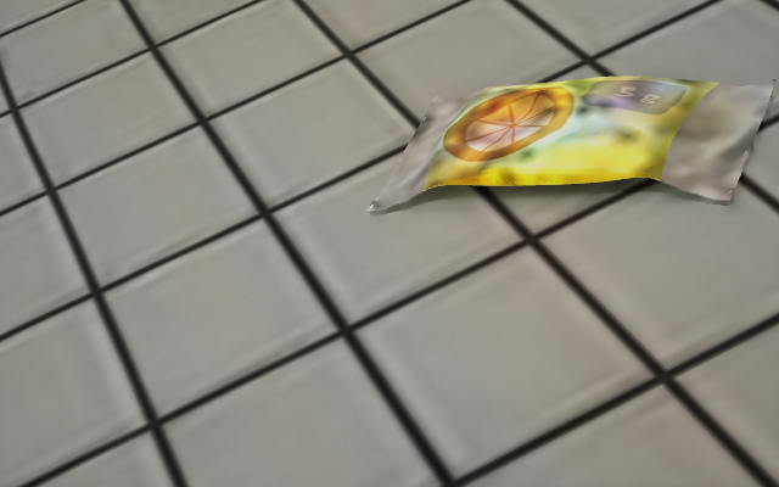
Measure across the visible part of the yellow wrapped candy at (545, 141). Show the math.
Actual size: about 7.1 cm
Opposite edges: (406, 146), (754, 135)
Size in the image = sqrt((754 - 406)^2 + (146 - 135)^2) = 348 px
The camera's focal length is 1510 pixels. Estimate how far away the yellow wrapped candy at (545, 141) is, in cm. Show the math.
Depth = focal length * actual size / size in the image = 1510 * 7.1 / 348 = 30.8 cm
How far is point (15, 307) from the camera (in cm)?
30.9
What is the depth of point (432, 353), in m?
0.261
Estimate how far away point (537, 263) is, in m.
0.273
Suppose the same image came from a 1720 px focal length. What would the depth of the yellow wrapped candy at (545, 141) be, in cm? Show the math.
Depth = focal length * actual size / size in the image = 1720 * 7.1 / 348 = 35.1 cm
